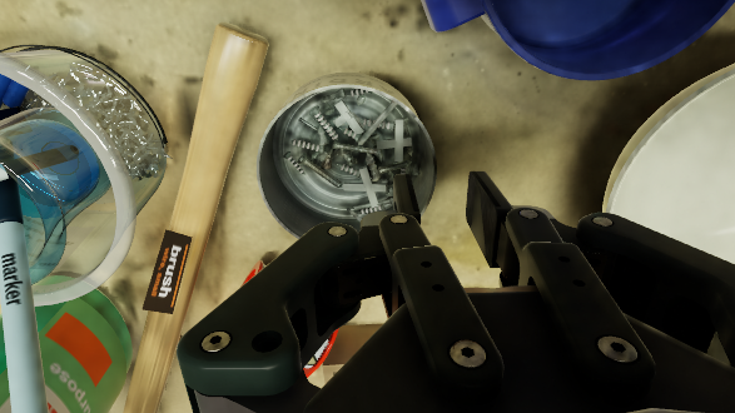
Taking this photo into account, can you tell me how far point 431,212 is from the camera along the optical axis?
0.813 feet

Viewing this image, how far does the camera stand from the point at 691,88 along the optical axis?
18.0 centimetres

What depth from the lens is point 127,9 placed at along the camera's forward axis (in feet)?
0.638

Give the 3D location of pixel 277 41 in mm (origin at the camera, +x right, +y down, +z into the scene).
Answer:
(-43, -79, 203)

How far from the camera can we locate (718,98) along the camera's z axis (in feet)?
0.686

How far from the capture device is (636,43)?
18.1 centimetres

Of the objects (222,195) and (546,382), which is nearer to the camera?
(546,382)

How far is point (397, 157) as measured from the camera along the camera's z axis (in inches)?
8.73

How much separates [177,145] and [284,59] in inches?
2.93

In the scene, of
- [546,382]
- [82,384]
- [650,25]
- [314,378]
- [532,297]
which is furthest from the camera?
[314,378]

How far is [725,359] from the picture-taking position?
0.089 meters

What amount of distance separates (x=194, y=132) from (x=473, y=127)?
0.141 metres

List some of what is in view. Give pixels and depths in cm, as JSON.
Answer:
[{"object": "wooden handle", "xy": [244, 61], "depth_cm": 19.0}, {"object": "marker", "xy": [29, 372], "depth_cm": 15.0}]

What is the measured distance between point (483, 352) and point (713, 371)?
1.64 inches

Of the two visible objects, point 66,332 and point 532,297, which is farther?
point 66,332

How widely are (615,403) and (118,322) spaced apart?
27.6 cm

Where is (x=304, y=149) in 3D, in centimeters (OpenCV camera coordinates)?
(-3.3, -3.0, 22.3)

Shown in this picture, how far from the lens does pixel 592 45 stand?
19.7cm
